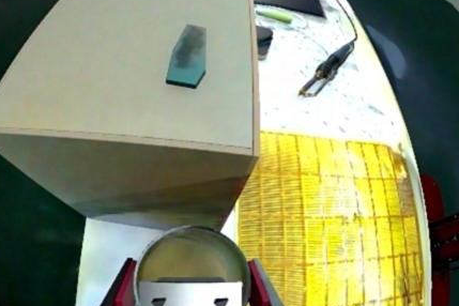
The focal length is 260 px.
As seen by the hand camera, should the hand move up or down to line up on the pale green cylinder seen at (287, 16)?
up
Please say whether the pale green cylinder lies to the right of the robot's hand. Answer yes or no.
yes
